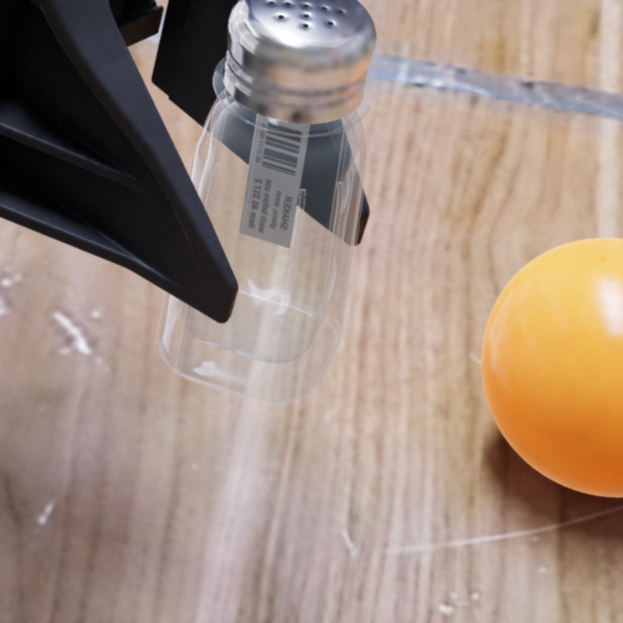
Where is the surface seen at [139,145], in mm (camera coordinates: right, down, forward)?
(-40, -38, 528)

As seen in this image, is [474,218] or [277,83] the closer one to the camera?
[277,83]

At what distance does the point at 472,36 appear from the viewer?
88.5cm

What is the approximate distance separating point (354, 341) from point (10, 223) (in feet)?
0.402

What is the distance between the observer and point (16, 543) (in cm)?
63.0

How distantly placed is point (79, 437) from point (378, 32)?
27.1cm

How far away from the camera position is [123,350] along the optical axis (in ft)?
2.309

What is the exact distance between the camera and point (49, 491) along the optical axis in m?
0.648

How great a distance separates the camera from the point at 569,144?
0.829m

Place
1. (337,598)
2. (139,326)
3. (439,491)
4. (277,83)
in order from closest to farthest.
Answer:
(277,83) < (337,598) < (439,491) < (139,326)

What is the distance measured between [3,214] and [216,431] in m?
0.145

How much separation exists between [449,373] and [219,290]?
188mm

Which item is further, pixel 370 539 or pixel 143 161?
pixel 370 539

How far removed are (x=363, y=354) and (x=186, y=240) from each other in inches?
7.36

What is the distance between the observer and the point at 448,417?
696mm

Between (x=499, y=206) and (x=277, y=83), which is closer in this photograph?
(x=277, y=83)

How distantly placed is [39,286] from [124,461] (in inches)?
3.43

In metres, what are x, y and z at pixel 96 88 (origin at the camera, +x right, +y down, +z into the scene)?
(-0.049, -0.051, 0.522)

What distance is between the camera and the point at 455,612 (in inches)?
24.72

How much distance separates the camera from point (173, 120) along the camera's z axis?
2.663ft

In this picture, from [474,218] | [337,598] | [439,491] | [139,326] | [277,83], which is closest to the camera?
[277,83]

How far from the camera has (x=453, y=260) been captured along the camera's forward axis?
762mm

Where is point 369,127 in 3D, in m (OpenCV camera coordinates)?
(0.021, -0.066, 0.823)
